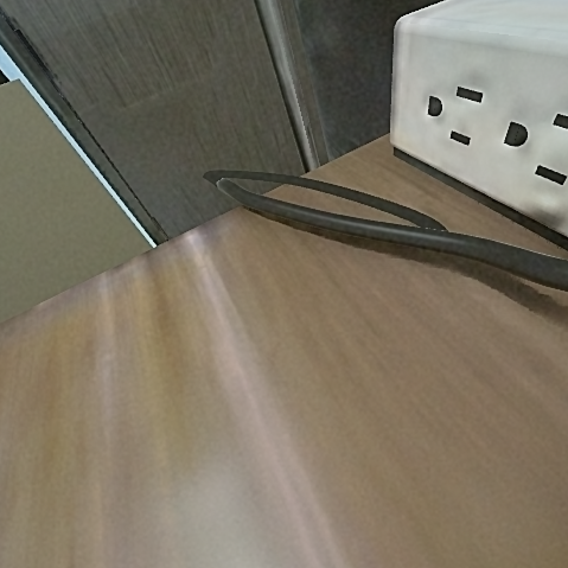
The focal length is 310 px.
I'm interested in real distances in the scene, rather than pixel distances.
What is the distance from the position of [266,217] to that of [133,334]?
6.6 cm

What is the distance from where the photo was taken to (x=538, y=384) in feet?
0.22

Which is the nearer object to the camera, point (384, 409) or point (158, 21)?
point (384, 409)

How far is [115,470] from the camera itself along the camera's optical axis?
0.08 meters

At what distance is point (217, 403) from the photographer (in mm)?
83

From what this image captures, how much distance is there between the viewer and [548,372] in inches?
2.63

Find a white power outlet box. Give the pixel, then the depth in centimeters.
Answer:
(523, 74), 7.1 centimeters

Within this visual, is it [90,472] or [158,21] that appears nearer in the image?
[90,472]

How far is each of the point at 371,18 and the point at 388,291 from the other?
18.5 cm

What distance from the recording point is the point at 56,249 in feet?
3.99

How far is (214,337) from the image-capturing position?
3.82 inches

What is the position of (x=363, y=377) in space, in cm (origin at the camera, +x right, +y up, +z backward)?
(2.1, -2.3, -7.7)

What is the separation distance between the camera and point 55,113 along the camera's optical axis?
3.325 feet

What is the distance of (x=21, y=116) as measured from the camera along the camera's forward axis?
940 millimetres

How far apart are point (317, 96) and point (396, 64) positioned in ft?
0.72

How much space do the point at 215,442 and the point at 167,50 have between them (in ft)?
4.31

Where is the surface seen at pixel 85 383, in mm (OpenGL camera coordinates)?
(-60, -30, -99)

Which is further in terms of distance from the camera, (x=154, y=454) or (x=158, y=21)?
(x=158, y=21)
